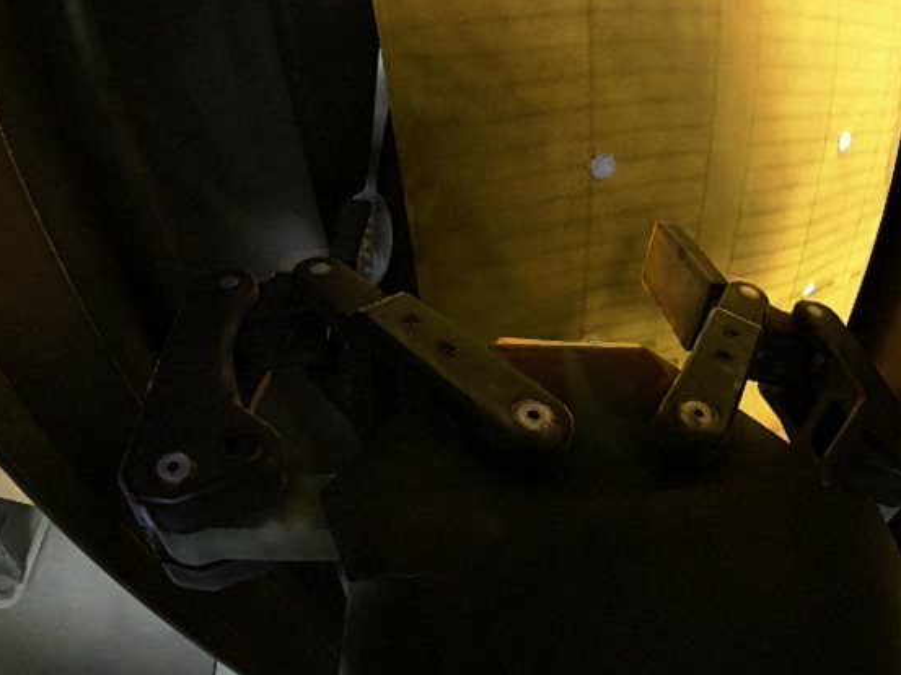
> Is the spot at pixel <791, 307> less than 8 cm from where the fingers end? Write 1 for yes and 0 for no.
0
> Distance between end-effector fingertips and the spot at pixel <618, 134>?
The gap is 4.4 cm.
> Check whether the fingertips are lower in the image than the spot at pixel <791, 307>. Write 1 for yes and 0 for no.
0.
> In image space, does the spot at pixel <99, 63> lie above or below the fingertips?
The spot at pixel <99, 63> appears above the fingertips in the photo.
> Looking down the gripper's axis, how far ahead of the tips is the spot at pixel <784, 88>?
Approximately 1.8 cm.
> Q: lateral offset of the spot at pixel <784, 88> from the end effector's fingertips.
That's 10.2 cm right.
